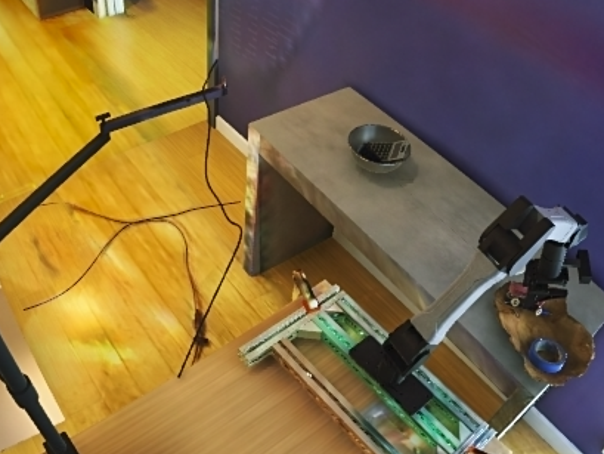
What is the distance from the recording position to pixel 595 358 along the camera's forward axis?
64.41 inches

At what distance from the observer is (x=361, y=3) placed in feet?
5.908

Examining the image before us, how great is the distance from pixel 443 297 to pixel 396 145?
29.73 inches

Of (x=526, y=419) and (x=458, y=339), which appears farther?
(x=526, y=419)

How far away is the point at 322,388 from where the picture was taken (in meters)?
1.163

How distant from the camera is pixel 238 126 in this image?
2.831 m

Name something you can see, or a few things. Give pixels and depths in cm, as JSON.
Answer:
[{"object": "metal bowl", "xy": [392, 136], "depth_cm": 176.4}]

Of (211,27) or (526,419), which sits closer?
(526,419)

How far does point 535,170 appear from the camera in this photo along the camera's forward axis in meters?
1.559

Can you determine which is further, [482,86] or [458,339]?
[482,86]

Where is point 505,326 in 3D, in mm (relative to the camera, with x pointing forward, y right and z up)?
(1323, 501, -245)

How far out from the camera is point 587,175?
1.422m

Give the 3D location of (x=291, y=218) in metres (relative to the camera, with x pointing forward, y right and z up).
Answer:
(2.237, -0.041, 0.035)

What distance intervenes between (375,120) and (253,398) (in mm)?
1100

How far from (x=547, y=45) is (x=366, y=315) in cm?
83.5

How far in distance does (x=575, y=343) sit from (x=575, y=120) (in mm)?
575

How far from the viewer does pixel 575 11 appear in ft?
4.048

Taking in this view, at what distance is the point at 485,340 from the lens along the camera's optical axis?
1.336m
